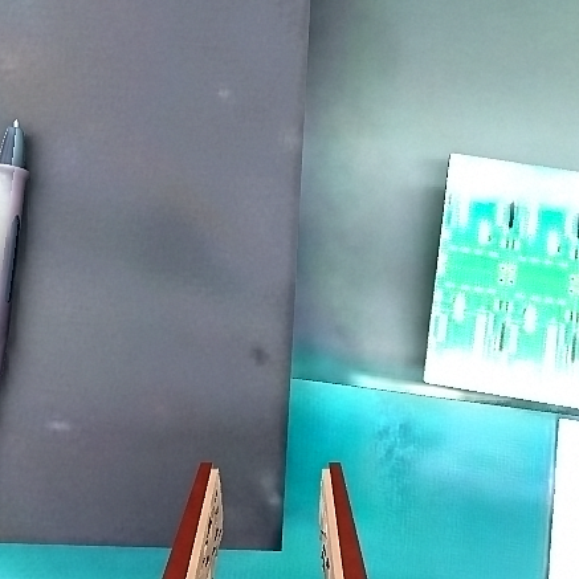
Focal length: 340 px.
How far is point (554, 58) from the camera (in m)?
0.261
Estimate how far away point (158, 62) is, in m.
0.165
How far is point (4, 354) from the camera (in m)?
0.148
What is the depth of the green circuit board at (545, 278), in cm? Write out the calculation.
Physical size ≈ 14.8 cm
Edges: (531, 399), (558, 169)
Size in the image = √((558 − 531)² + (399 − 169)²) = 232 px
Distance = focal length × physical size / size in the image = 340 × 14.8 / 232 = 21.7 cm
